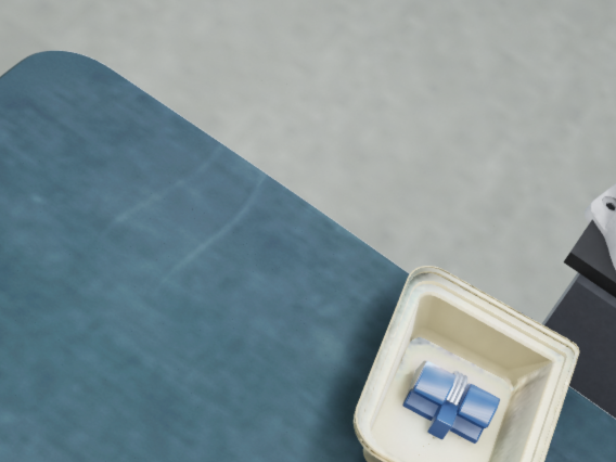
<question>Could you estimate how much farther the surface at <460, 94> is from the camera than the beige food container at <469, 328>?</question>
<answer>Relative to the beige food container at <469, 328>, the surface at <460, 94> is further back by 1.45 m.</answer>
<question>Which is the more faraway one, the surface at <192, 262> or the surface at <362, 172>?</question>
<answer>Out of the surface at <192, 262> and the surface at <362, 172>, the one further from the camera is the surface at <362, 172>.</answer>
<question>how far is it the surface at <483, 223> to the surface at <106, 93></question>
<answer>The distance of the surface at <483, 223> from the surface at <106, 93> is about 1.30 m.</answer>
<question>Camera distance of the surface at <106, 93>?</question>
<answer>The surface at <106, 93> appears at a camera distance of 1.85 m.</answer>
<question>Estimate the true distance between the beige food container at <469, 328> and the surface at <460, 94>.</question>
<answer>Taking depth into account, the beige food container at <469, 328> and the surface at <460, 94> are 1.47 m apart.</answer>
